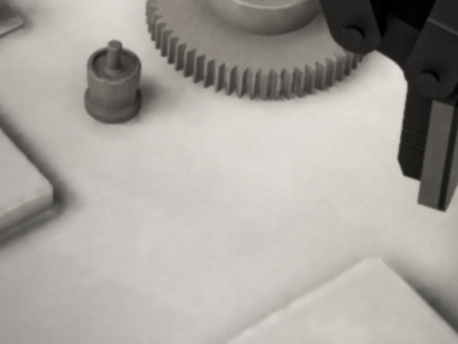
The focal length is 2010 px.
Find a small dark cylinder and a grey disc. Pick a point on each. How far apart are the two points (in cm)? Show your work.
Small dark cylinder: pixel (105, 101), depth ≈ 51.6 cm
Grey disc: pixel (289, 38), depth ≈ 53.5 cm
Gap across the image ≈ 4.9 cm
Depth gap = 53.5 − 51.6 = 1.9 cm
Straight-line distance = √(gap across the image² + depth gap²) = √(4.9² + 1.9²) = 5.3 cm
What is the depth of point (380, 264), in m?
0.479
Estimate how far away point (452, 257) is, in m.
0.501
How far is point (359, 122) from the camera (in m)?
0.530
